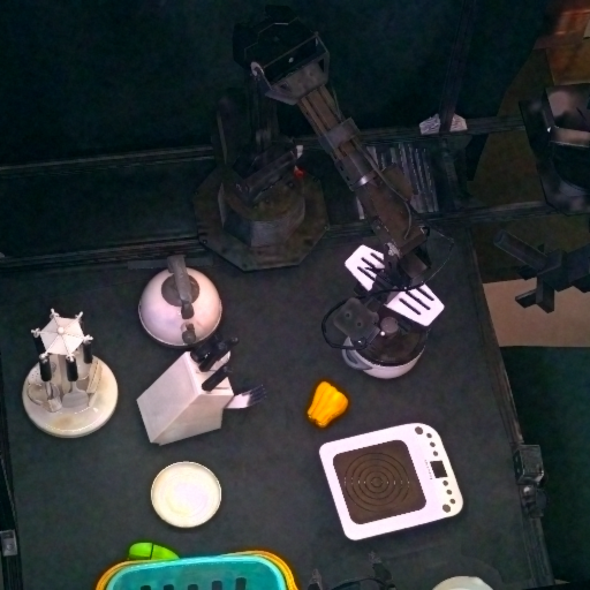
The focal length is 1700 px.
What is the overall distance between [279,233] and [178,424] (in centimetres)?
35.3

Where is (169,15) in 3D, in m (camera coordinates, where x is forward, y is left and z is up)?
(2.494, 0.183, 0.409)

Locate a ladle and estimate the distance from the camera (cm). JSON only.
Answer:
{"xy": [50, 393], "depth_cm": 239.9}

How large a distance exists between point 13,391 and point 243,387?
338mm

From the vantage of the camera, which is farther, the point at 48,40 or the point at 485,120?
the point at 485,120

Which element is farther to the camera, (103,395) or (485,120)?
(485,120)

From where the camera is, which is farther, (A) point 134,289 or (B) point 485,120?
(B) point 485,120

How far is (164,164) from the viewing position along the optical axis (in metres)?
2.705

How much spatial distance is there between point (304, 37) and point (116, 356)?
0.584 meters

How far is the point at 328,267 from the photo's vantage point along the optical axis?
8.640 feet

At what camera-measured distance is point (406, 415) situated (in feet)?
8.265

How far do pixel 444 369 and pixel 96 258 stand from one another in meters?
0.554

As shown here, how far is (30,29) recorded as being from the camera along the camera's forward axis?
2.386 meters

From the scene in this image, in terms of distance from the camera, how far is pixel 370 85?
2.716 m

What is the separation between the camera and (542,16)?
270.8 cm

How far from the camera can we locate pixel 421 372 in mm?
2555

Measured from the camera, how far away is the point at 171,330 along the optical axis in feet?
8.249

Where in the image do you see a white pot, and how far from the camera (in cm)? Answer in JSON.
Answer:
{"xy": [383, 370], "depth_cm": 251.0}

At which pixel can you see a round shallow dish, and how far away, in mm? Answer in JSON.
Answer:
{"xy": [187, 490], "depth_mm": 2438}

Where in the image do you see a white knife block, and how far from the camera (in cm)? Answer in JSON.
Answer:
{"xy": [178, 409], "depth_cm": 240.1}

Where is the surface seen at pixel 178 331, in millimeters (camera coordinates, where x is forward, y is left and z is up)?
(2515, 173, -54)

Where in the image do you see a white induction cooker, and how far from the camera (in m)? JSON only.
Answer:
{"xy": [382, 497], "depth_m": 2.416}
